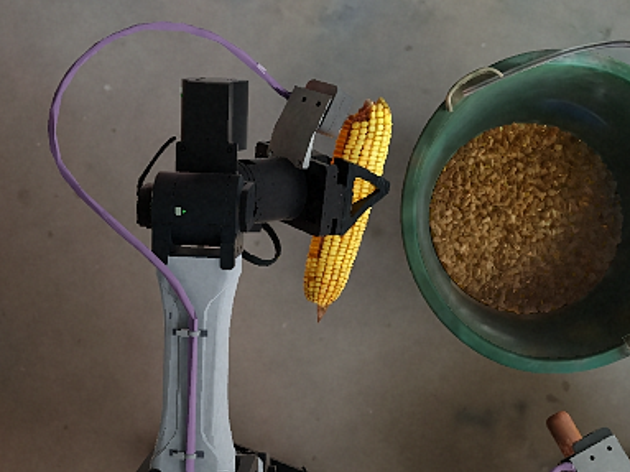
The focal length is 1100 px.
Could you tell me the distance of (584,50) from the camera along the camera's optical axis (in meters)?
1.092

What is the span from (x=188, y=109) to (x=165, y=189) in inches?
3.12

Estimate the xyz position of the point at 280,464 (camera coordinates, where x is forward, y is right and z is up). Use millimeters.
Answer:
(1305, -41, -271)

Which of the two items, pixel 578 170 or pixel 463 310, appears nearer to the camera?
pixel 463 310

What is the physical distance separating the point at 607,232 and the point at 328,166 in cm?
49.9

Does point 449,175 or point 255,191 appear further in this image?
point 449,175

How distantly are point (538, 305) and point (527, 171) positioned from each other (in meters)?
0.159

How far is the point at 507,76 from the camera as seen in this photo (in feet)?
3.566

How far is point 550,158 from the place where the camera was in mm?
1321

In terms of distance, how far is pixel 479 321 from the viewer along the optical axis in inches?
46.26

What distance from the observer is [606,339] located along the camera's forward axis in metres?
1.117

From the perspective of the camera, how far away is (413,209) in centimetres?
110.0

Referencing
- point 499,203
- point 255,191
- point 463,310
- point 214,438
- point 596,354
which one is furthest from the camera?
point 499,203

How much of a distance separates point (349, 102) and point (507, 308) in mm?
452

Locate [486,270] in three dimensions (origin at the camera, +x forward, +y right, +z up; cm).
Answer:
(131.1, 20.3, -4.1)

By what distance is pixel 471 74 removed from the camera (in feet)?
3.546

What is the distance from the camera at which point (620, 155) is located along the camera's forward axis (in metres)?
1.257
